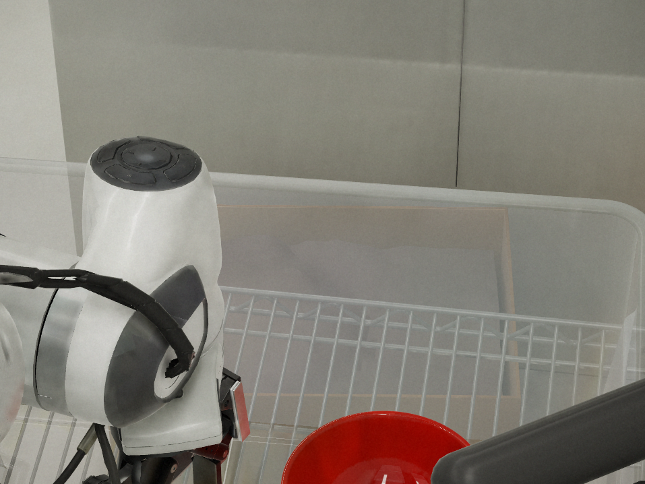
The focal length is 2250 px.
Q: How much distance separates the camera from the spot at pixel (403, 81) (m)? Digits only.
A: 2.57
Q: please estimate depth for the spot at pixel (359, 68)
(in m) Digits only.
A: 2.57
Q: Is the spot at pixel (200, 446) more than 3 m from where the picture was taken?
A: No.
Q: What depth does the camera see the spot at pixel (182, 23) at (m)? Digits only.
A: 2.56
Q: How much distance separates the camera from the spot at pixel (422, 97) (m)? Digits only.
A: 2.58
